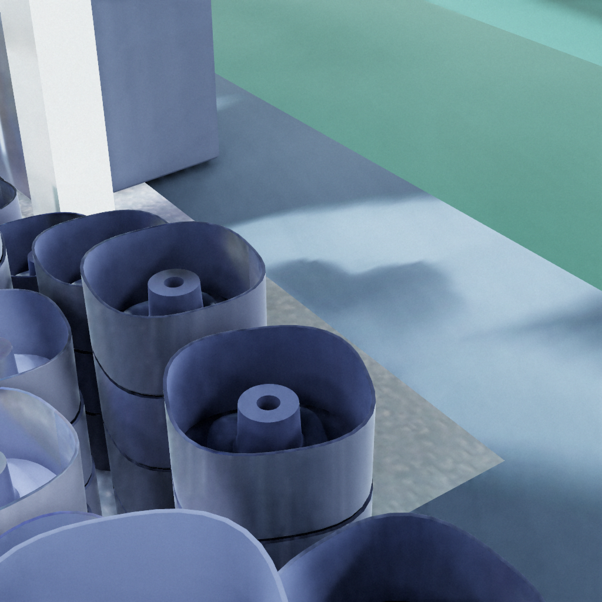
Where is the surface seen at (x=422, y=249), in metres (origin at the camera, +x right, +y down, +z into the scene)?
(0.099, -0.042, 0.845)

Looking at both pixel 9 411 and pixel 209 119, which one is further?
pixel 209 119

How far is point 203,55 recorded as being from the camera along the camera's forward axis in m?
0.919

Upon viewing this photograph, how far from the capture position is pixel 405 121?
106.3 centimetres

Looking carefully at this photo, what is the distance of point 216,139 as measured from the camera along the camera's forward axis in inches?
38.12

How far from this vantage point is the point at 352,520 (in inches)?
15.88

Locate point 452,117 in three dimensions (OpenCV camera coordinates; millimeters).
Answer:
(156, -189, 1071)

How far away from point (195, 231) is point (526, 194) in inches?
18.99

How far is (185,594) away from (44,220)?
451 mm

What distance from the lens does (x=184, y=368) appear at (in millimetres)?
430

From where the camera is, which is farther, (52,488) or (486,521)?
(486,521)

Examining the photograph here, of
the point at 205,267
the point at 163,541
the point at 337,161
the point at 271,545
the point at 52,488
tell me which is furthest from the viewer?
the point at 337,161

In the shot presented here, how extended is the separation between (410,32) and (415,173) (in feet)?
1.302

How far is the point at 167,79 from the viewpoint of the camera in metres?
0.905

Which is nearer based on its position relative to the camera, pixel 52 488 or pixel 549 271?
pixel 52 488

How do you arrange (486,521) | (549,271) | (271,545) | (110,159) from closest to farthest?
(271,545)
(486,521)
(549,271)
(110,159)

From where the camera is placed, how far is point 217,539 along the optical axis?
0.288m

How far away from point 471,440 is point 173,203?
1.280ft

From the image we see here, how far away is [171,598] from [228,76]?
932mm

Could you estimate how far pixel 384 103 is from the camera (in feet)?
3.618

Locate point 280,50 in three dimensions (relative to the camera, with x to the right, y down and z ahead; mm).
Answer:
(-24, -300, 1244)

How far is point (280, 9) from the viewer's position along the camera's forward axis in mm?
1375

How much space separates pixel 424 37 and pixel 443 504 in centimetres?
81.3
